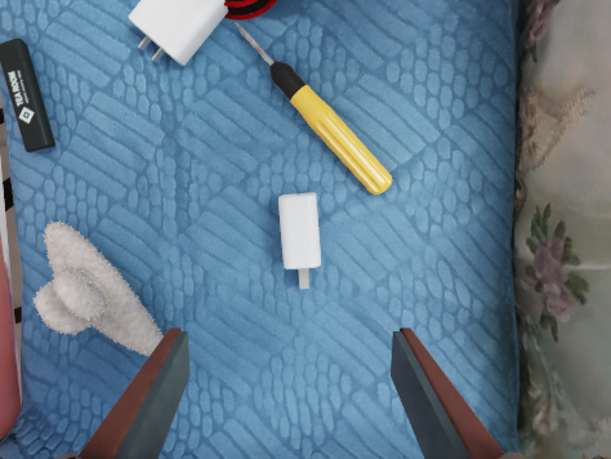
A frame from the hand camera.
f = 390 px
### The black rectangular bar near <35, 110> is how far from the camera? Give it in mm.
Depth: 263 mm.

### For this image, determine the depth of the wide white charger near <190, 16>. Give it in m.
I'd say 0.237 m.

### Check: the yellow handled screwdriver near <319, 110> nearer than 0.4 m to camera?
Yes

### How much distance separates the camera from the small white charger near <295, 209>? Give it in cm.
It's about 24.0 cm away.

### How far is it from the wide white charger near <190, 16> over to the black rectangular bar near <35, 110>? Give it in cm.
I get 13.2 cm.

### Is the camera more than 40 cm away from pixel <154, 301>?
No

